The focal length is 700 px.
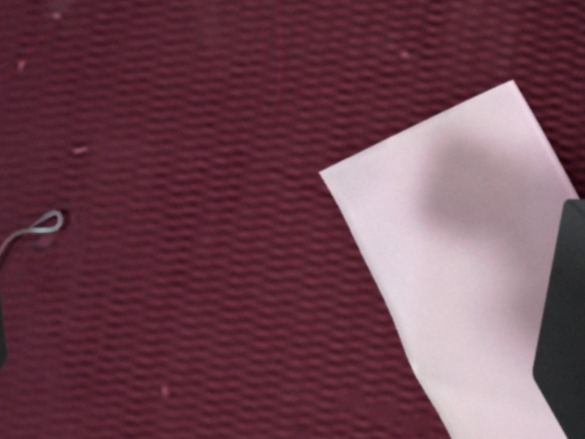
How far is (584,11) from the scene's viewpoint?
0.611ft

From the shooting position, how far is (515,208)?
184 millimetres

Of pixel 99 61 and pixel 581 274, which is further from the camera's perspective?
pixel 99 61

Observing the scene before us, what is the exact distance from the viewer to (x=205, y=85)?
18.9cm

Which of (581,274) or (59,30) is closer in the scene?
(581,274)

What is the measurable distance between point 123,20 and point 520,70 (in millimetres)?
109

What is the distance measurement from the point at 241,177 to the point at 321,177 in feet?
0.07

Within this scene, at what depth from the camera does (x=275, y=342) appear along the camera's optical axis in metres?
0.19

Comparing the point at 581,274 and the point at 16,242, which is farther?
the point at 16,242

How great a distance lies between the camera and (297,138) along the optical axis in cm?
18.8

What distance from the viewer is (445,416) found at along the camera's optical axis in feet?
0.60

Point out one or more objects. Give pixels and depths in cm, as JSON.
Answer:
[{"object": "loose thread", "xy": [58, 225], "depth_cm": 18.7}]

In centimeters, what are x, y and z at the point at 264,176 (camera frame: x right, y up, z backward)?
(-0.7, 1.2, -18.8)

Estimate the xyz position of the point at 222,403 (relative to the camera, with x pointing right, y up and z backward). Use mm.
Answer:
(-19, -49, -187)

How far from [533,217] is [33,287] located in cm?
13.5

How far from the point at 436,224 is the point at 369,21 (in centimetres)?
5.8

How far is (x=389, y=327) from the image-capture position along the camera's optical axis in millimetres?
186

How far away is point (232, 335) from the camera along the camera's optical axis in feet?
0.61
